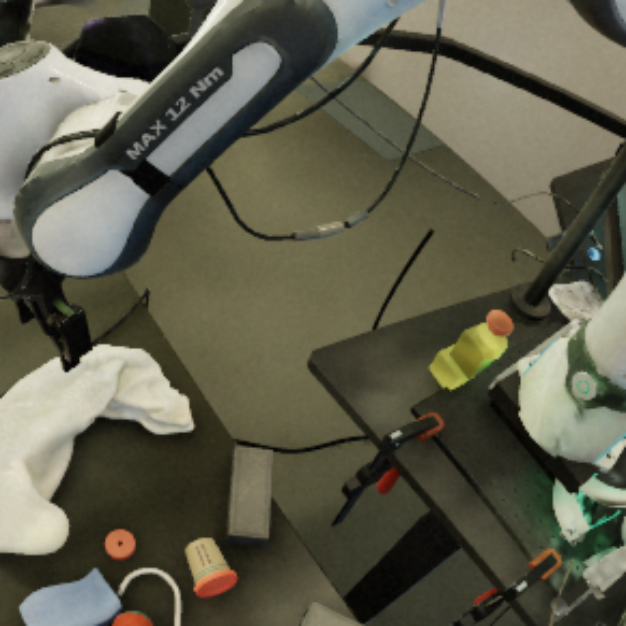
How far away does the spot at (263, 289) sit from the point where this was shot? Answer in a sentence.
In camera coordinates, the spot at (263, 289) has a depth of 2.02 metres.
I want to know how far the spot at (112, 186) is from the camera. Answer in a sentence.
Judging by eye, the spot at (112, 186) is 0.38 metres from the camera.
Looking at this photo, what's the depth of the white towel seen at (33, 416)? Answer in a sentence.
The depth of the white towel seen at (33, 416) is 0.73 metres.
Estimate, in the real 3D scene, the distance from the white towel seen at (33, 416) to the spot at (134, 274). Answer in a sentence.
The vector from the white towel seen at (33, 416) to the spot at (134, 274) has a length of 1.27 metres.
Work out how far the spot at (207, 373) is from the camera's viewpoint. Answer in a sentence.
In this image, the depth of the spot at (207, 373) is roughly 1.77 metres.
